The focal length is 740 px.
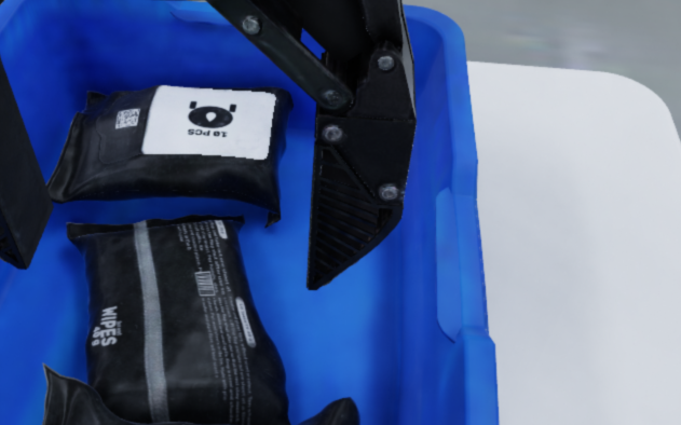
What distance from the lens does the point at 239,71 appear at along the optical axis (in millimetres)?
410

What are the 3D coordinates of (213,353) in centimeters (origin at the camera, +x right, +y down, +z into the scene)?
(-5.2, 5.8, 30.5)

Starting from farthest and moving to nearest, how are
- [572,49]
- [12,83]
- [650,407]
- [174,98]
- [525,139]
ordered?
[572,49] > [525,139] > [174,98] > [12,83] > [650,407]

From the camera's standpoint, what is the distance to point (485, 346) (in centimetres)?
25.5

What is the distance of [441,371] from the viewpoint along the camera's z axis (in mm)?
275

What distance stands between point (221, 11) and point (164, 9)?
0.258 m

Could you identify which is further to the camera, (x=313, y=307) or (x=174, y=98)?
(x=174, y=98)

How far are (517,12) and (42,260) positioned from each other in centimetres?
172.8

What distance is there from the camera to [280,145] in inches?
15.40

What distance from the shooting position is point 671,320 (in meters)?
0.361

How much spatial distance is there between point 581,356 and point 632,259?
7.1cm

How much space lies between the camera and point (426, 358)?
293 mm

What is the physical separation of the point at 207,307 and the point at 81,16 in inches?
7.32

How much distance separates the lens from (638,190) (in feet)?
1.376

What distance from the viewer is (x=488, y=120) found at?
453 millimetres

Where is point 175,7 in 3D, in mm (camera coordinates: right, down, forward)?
(-88, -109, 394)

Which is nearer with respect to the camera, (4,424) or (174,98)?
(4,424)
